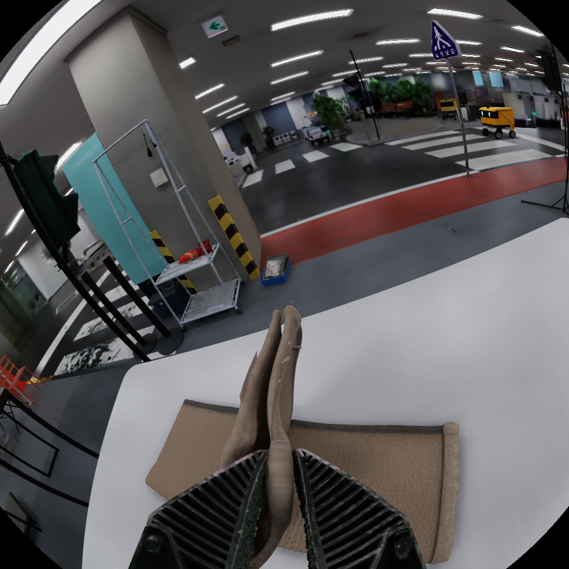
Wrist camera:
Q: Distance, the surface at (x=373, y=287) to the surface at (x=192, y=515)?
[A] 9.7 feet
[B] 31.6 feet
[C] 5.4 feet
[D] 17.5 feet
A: C
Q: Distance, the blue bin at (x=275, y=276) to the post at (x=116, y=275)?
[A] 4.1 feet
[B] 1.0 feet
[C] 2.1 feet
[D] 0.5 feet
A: A
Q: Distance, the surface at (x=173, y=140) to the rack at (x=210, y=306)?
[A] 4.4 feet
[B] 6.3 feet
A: A
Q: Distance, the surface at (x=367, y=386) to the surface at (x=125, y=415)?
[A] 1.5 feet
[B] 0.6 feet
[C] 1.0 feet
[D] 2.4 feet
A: A
